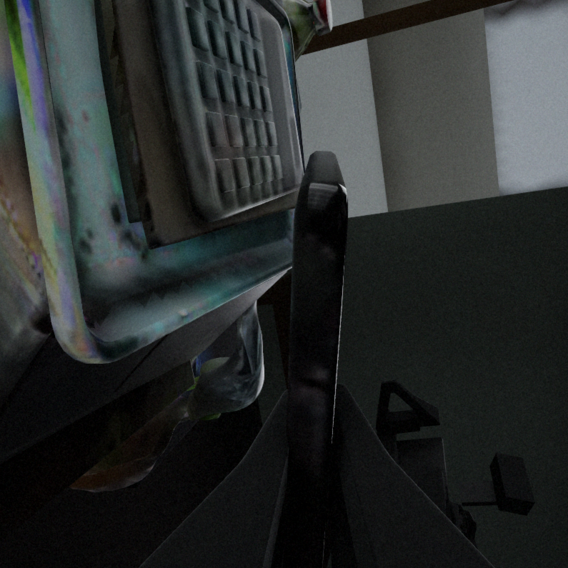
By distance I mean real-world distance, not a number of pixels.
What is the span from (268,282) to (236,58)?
197 mm

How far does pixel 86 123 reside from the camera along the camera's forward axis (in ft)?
0.502

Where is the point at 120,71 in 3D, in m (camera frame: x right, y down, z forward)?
(-0.061, -0.079, 0.153)

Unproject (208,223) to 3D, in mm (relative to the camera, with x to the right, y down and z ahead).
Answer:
(-38, -31, 206)

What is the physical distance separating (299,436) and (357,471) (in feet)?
0.045

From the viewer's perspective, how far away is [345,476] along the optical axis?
7.3 centimetres

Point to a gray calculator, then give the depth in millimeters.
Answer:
(238, 174), 202 millimeters

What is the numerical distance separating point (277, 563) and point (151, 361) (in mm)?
250

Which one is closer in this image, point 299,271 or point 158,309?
point 299,271

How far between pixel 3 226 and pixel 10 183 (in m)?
0.015

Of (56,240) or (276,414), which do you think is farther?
(56,240)

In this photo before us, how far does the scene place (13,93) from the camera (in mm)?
126

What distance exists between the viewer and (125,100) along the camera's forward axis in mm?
156

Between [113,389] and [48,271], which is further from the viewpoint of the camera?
[113,389]

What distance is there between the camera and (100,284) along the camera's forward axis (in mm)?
156

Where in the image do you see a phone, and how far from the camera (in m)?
(309, 348), 0.070 m

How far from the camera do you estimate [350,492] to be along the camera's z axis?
6.7 centimetres

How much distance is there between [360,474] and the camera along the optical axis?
0.065 metres

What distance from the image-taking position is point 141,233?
0.585 ft
